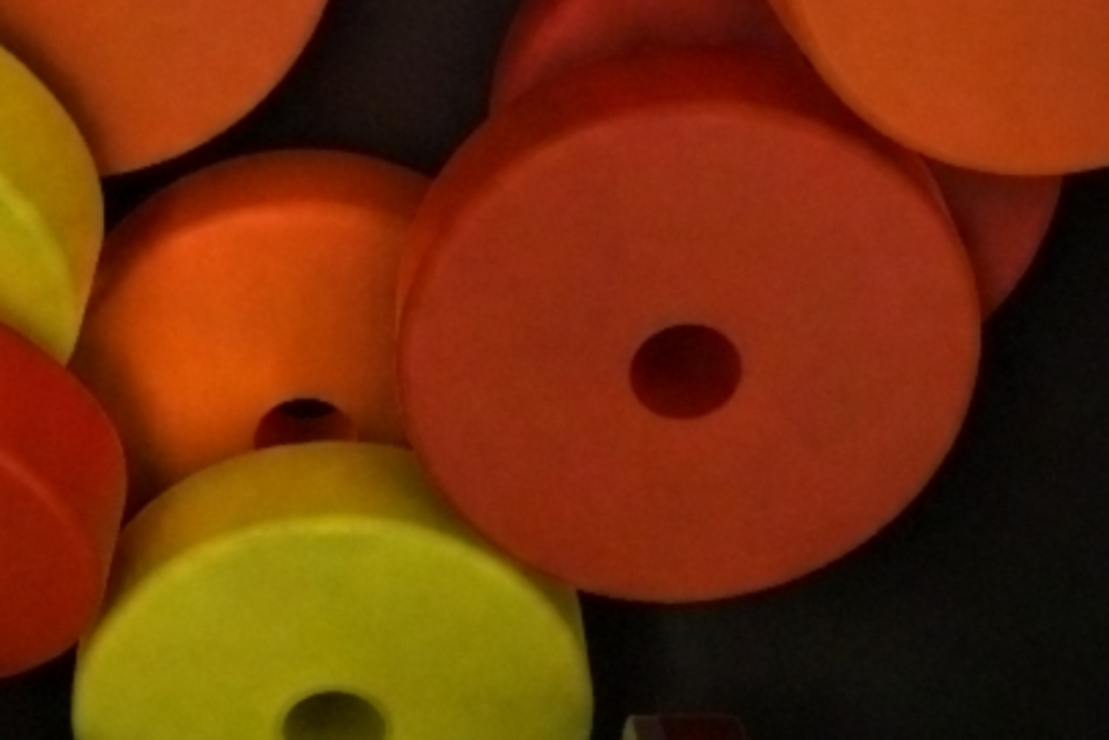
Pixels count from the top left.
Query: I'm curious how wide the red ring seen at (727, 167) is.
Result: 3.6 cm
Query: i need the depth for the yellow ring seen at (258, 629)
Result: 15.1 cm
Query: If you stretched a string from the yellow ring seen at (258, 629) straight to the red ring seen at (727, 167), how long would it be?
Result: 4.4 cm
